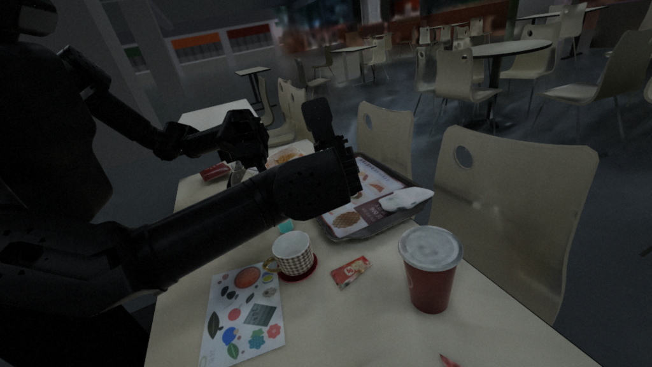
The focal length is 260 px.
the dark gray serving tray near (418,208) further than 1400 millimetres from cam No
Please tell me the depth of the white crumpled napkin near (397,201) as seen from the camera. Report lengths in mm. The white crumpled napkin near (397,201) sits about 643 millimetres away.
How far does the camera sit from the white brown patterned mug near (293,263) in mm? 512 millimetres.
Estimate the camera's range to the point at (362,206). Report lengths in mm. It's roughly 697 millimetres from the lens.
If you measured from the camera, would the point at (295,162) or the colourful printed sheet near (239,295) be closer? The point at (295,162), by the look of it.
